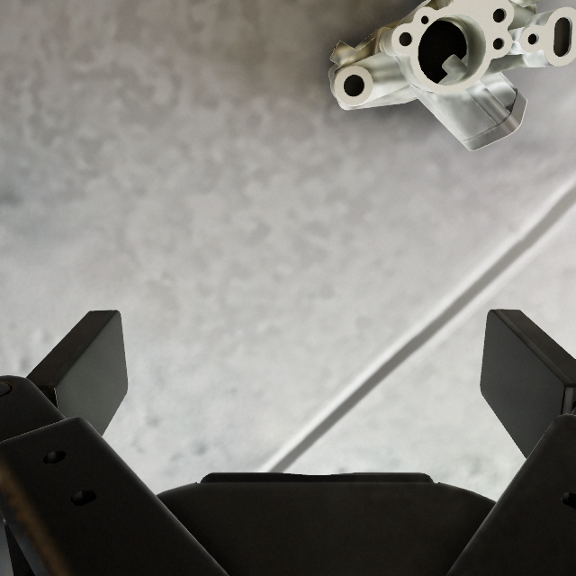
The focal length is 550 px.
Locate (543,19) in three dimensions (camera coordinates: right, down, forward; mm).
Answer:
(89, -94, 193)

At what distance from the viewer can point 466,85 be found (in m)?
0.196

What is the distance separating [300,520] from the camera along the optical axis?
0.062 meters

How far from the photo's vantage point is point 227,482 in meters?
0.069

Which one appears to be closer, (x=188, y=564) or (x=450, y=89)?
(x=188, y=564)

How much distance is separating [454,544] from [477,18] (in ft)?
0.600

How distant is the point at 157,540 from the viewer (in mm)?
50

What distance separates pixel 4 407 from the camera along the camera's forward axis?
80 millimetres

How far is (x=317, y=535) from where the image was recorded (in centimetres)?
6.0

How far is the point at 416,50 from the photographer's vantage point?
0.193 metres

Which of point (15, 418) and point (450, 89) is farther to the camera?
point (450, 89)

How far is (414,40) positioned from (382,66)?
0.029 meters

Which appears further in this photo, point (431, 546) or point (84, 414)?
point (84, 414)

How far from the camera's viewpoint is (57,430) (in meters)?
0.067

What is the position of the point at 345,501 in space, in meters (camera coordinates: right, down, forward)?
(0.007, 0.025, 0.065)

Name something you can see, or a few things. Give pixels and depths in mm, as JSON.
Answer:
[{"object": "grey carburetor", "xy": [479, 97], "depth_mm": 211}]

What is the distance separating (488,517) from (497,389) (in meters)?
0.074
